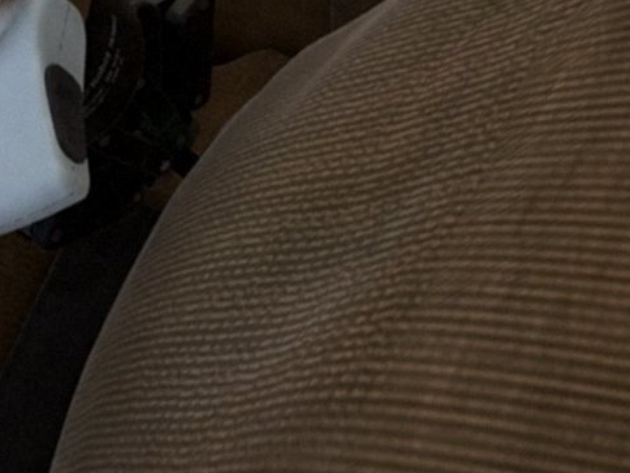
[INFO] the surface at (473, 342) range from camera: 33.0 cm.
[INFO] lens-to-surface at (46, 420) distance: 64.7 cm.
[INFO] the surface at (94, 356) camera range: 54.1 cm.
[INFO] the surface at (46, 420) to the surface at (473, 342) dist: 35.6 cm.
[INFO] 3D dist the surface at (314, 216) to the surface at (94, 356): 14.4 cm.
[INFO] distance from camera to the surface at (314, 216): 43.2 cm.
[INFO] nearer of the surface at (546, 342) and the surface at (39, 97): The surface at (546, 342).
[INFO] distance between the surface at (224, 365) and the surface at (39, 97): 10.4 cm.
